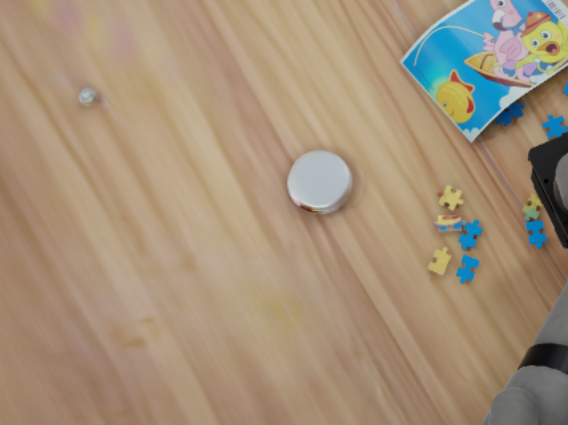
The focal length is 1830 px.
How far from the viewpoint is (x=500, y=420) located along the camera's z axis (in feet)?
3.938

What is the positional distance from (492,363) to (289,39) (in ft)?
1.161

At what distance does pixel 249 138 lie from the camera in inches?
65.11

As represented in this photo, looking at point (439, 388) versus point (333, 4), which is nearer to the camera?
point (439, 388)

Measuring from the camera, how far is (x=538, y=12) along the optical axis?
1659 millimetres

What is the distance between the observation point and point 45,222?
164.4cm

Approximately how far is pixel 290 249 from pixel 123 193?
0.161 m

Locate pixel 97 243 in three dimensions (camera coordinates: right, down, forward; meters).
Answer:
(-0.167, 0.028, 1.635)

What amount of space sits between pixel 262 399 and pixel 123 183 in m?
0.236

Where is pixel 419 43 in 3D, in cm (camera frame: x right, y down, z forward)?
(12.3, -15.3, 164.9)

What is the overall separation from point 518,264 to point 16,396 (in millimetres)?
455

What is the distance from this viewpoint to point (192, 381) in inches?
62.70

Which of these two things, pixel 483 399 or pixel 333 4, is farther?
pixel 333 4

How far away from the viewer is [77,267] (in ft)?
5.346

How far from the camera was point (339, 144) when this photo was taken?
164.7cm

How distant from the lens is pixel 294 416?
1.578 metres
